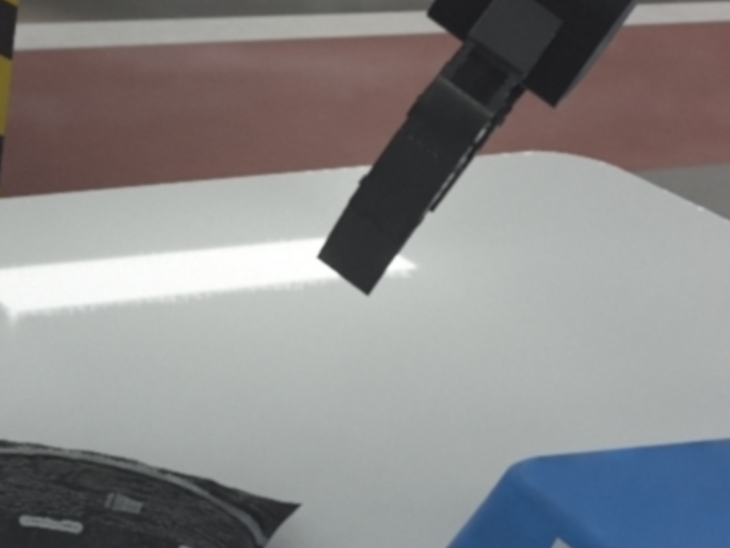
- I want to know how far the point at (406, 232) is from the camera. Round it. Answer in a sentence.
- The distance between the lens and the point at (406, 232) is 0.85 m.
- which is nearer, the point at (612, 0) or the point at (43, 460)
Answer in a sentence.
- Of the point at (612, 0) and the point at (43, 460), nearest the camera position is the point at (612, 0).
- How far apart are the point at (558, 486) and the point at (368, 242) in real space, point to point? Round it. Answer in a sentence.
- The direct distance between the point at (558, 486) and the point at (368, 242) works out to 0.12 m.
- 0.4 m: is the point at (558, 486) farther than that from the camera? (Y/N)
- Y
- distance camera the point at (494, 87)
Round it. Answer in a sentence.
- The point at (494, 87) has a depth from the camera of 0.87 m.
